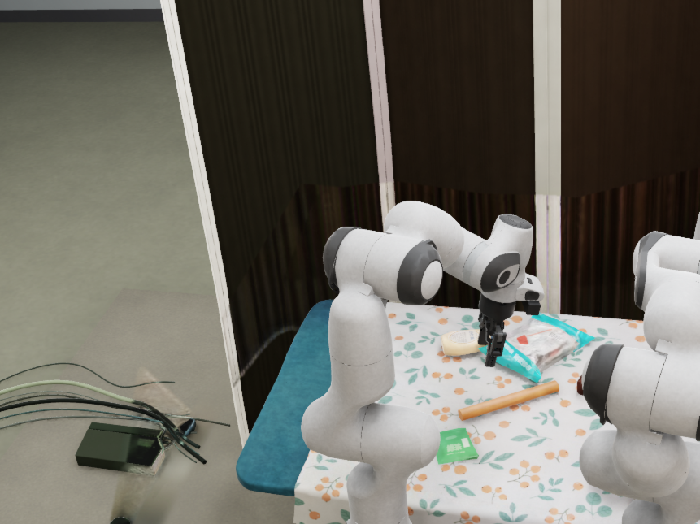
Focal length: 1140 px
- Please compare the wooden rod at (474, 411) and the dark rectangular box at (101, 446) and say which is nearer to the camera.
- The wooden rod is closest.
- what length is the dark rectangular box at (101, 446)
[m]
- 0.29 m or so.
- If you measured straight from the dark rectangular box at (101, 446) to the green packet at (451, 447) with a ruler, what would you get? [m]
- About 1.56 m, straight-line.
